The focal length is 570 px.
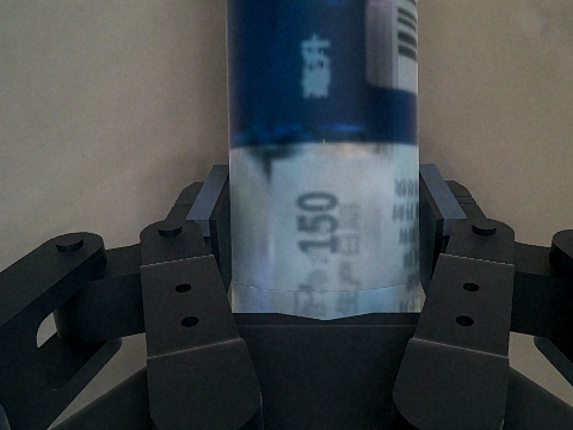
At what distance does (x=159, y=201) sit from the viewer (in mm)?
178

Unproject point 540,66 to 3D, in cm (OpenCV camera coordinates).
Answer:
(7.6, -4.5, 16.8)

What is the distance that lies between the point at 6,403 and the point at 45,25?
4.89 inches

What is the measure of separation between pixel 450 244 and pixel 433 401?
0.051 meters

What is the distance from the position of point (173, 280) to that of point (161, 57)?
105 mm

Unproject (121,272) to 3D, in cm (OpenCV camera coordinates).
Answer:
(-3.2, 1.1, 11.2)

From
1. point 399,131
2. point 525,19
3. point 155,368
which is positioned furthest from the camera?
point 525,19

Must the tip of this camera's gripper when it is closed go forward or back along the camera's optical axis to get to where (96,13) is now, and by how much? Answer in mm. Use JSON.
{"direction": "forward", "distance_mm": 20}

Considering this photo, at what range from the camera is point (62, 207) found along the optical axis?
18.0cm

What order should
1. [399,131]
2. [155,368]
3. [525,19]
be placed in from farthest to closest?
[525,19] → [399,131] → [155,368]

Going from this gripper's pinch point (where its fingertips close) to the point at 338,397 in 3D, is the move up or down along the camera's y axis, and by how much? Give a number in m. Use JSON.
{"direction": "down", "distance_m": 0.027}

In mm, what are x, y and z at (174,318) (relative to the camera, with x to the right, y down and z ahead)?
(-16, 14, 81)

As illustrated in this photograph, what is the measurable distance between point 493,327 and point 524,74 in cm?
11.8

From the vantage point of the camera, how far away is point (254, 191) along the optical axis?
12.6cm

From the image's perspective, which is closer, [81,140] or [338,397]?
[338,397]

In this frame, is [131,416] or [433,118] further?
[433,118]

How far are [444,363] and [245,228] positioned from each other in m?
0.070

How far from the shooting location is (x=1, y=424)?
81 mm

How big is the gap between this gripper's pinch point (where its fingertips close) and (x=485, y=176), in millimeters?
54

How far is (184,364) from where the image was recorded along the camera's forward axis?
0.068 m

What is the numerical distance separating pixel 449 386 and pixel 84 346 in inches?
3.09

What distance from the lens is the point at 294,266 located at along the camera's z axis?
121 mm

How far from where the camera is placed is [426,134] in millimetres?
171

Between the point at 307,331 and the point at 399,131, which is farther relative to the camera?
the point at 399,131

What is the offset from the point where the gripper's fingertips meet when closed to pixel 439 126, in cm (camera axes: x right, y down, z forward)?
(3.6, -2.4, 1.6)

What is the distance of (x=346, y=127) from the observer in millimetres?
118

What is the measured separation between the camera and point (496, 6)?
167mm
